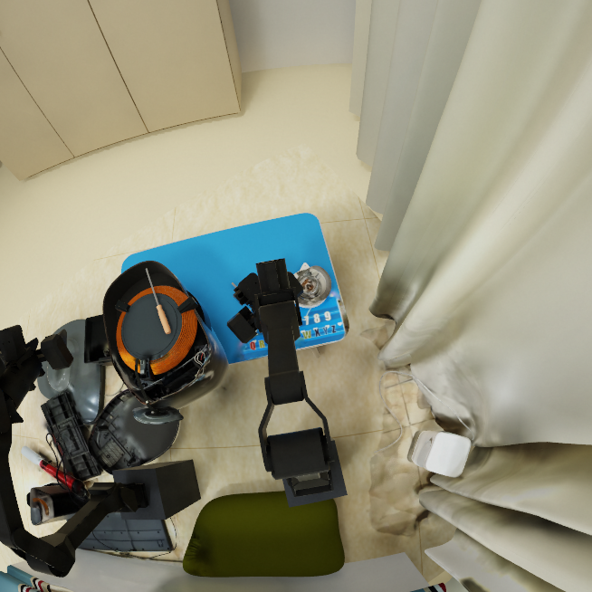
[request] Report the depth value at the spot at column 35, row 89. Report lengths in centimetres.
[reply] 102.8 cm.
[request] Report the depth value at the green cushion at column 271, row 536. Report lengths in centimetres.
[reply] 73.9 cm.
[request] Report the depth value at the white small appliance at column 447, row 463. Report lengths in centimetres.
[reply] 69.2 cm.
